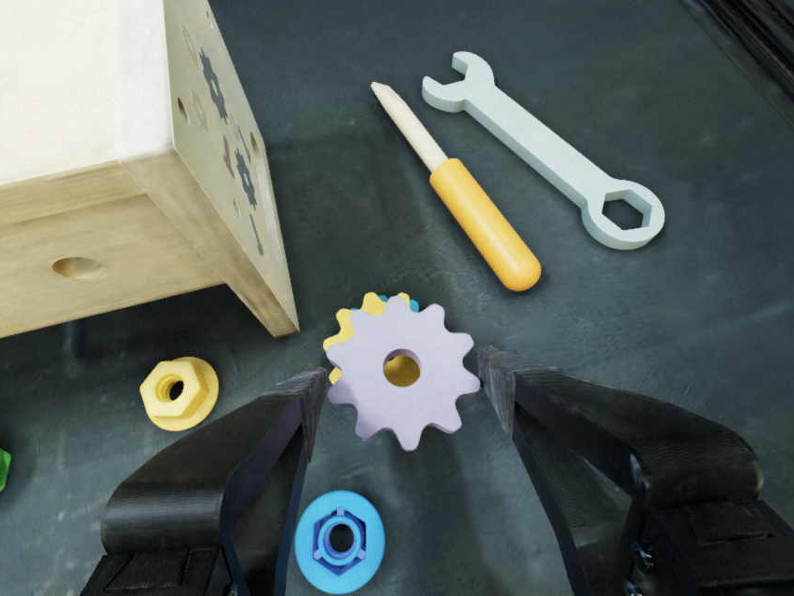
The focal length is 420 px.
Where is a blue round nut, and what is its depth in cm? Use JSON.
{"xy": [352, 509], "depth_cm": 16.3}
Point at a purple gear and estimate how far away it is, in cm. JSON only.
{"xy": [357, 363], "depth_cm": 14.5}
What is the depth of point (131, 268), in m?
0.13
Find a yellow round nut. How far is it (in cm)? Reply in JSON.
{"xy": [157, 410], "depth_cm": 18.0}
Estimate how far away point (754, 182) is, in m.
0.23
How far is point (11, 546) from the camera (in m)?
0.17
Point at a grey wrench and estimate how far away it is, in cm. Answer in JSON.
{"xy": [562, 167], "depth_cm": 22.9}
